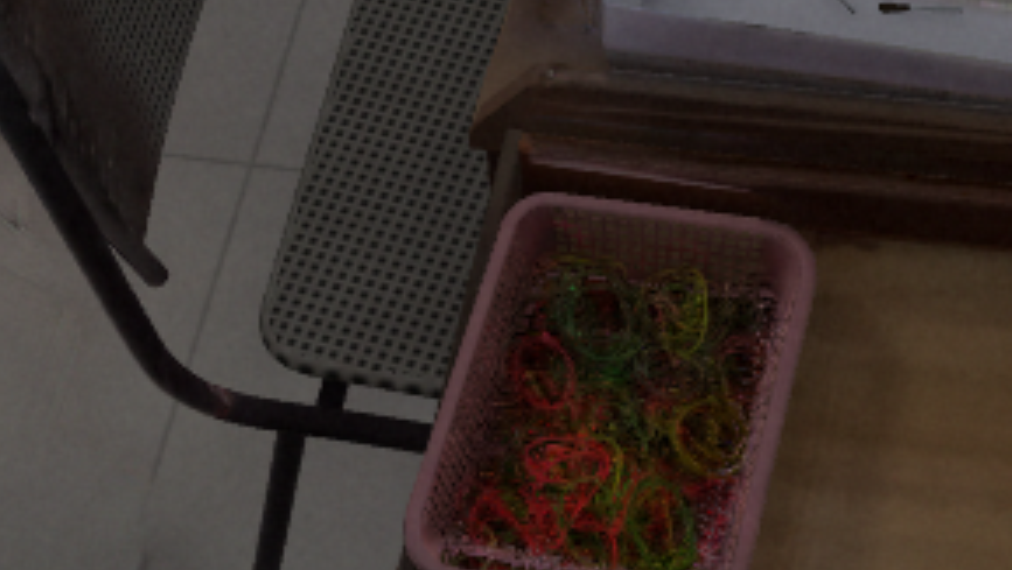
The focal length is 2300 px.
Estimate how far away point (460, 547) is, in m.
1.108
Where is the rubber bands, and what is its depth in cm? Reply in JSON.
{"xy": [597, 491], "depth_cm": 112.4}
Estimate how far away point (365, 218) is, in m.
1.538
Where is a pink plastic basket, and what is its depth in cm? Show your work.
Pixel: (796, 278)
Endpoints: (452, 373), (776, 450)
Size in pixels = sqrt((776 - 452)^2 + (450 - 373)^2) = 333 px
Physical size ≈ 15.9 cm
Depth = focal length * physical size / size in pixels = 2300 * 15.9 / 333 = 109.8 cm
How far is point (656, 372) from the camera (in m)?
1.141
